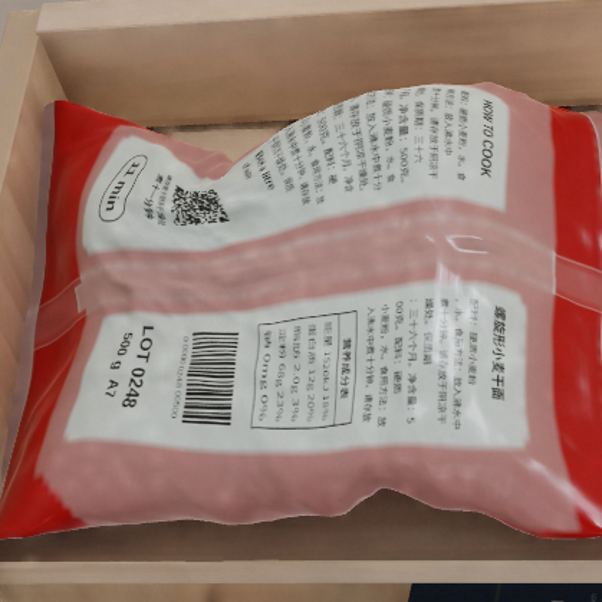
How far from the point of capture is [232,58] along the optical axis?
1.02m

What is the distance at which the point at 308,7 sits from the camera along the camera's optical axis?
3.295ft

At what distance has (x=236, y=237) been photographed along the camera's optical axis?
94.6 cm

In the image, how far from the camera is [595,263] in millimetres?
933

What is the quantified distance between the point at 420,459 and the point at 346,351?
44 mm

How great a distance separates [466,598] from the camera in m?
1.09

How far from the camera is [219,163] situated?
3.231ft

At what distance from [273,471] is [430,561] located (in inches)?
2.32

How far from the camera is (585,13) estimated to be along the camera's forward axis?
98.3 centimetres

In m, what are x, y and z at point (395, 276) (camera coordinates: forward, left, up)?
(0.917, -0.029, 0.008)

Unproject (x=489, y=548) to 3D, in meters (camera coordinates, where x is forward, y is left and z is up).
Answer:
(0.919, -0.059, -0.077)

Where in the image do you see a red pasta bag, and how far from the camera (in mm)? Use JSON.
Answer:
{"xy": [276, 290], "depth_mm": 933}

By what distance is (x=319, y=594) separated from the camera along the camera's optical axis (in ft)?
3.90
